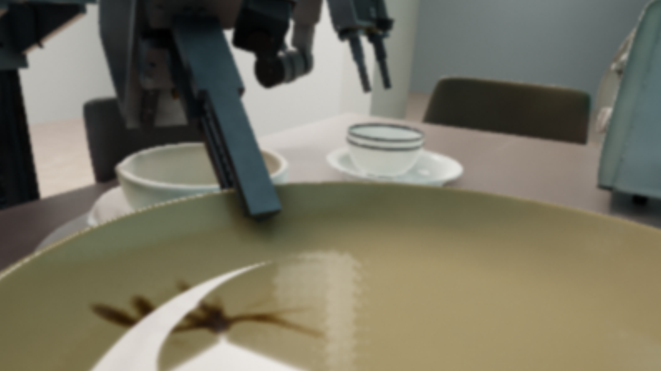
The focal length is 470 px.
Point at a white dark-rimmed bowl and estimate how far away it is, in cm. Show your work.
Pixel: (400, 135)
Edge pixels: (347, 135), (424, 135)
Size in the image = 424 − 347 = 77 px
True size ≈ 12.0 cm
Depth = focal length × true size ÷ size in the image = 470 × 12.0 ÷ 77 = 73.2 cm
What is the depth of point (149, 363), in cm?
10.5
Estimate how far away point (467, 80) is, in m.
1.207
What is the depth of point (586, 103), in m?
1.057
